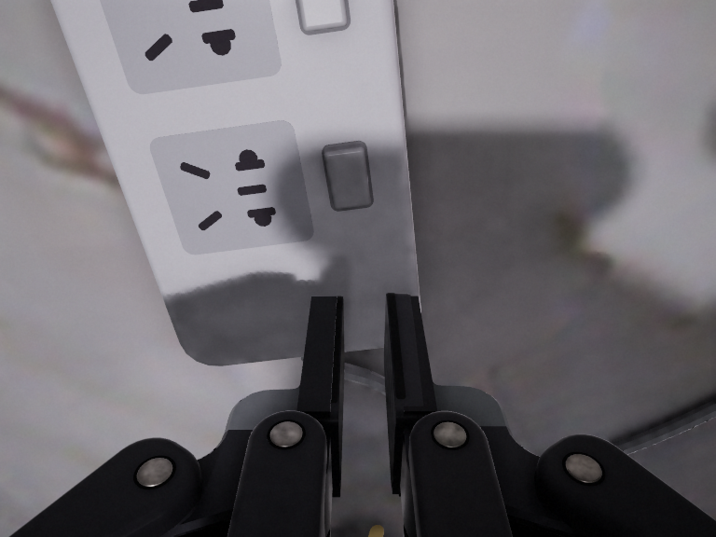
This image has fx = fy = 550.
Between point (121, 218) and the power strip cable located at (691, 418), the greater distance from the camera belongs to the power strip cable located at (691, 418).
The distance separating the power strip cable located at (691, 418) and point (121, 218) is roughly 223 millimeters.
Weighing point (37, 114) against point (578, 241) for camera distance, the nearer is point (37, 114).
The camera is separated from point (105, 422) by 218 millimeters.
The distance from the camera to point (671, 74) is 154 millimeters.
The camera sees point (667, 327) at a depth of 199 millimeters.
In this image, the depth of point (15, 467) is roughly 231 millimeters.
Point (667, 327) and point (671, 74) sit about 92 millimeters from each other.
